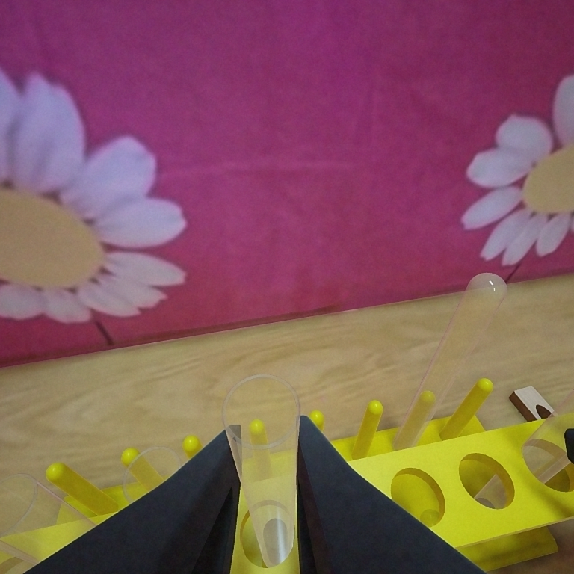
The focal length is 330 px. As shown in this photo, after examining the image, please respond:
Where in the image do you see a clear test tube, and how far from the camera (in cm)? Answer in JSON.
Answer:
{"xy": [251, 430], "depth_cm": 8.4}

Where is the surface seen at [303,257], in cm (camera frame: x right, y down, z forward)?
(1.3, -2.3, 26.1)

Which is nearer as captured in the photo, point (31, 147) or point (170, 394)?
point (31, 147)

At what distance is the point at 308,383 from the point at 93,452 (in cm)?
16.9

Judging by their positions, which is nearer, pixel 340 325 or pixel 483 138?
pixel 483 138

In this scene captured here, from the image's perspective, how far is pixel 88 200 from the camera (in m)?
0.184

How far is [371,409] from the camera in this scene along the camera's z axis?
0.586ft

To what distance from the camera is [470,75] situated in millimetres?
209

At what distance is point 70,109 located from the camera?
0.159 m

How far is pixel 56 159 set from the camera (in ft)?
0.545

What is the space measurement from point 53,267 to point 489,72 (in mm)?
305

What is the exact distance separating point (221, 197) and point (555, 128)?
24.3 cm

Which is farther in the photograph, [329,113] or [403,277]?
[403,277]

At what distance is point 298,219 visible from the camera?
0.240 meters

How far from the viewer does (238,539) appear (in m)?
0.130

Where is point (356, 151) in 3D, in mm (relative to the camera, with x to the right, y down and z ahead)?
(47, -93, 225)

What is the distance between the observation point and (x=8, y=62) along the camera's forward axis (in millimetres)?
140

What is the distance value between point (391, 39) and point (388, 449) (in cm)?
26.0
